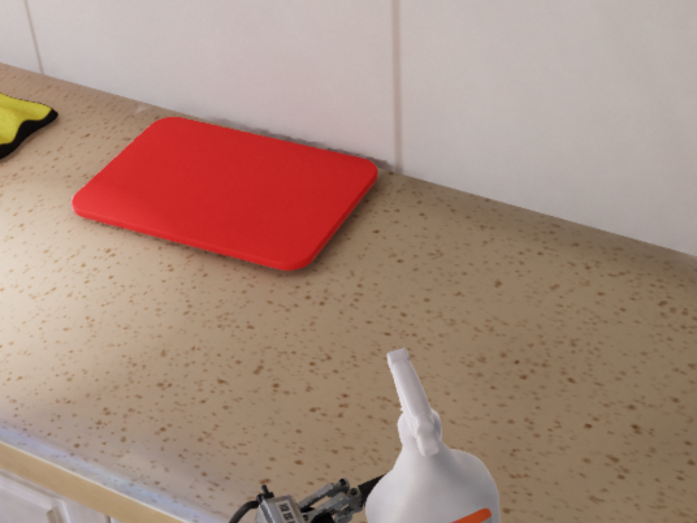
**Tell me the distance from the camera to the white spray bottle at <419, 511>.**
0.92 meters

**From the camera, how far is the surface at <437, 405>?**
1.27 meters

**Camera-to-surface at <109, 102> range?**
1.79 meters

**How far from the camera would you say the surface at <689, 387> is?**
1.27 meters

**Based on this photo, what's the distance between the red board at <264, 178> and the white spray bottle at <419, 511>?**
0.74 meters

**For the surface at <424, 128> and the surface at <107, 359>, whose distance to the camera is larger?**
the surface at <424, 128>

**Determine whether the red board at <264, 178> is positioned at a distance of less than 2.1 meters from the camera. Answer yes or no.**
yes

